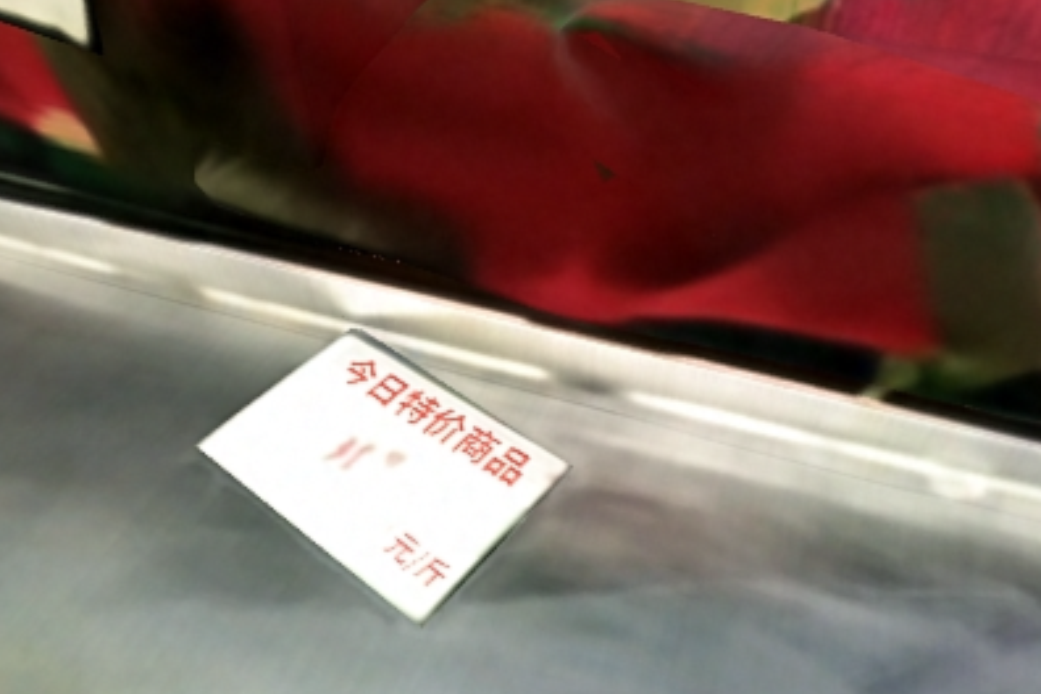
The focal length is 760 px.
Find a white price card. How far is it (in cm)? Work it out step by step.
Pixel: (421, 495)
Edges: (315, 542), (443, 383)
Size in pixels = √((443 - 315)² + (542 - 383)²) = 204 px
Real size ≈ 9.3 cm
Distance = focal length · real size / size in pixels = 760 · 9.3 / 204 = 34.6 cm
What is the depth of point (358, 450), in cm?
32.9
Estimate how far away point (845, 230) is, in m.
0.27
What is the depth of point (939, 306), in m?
0.31
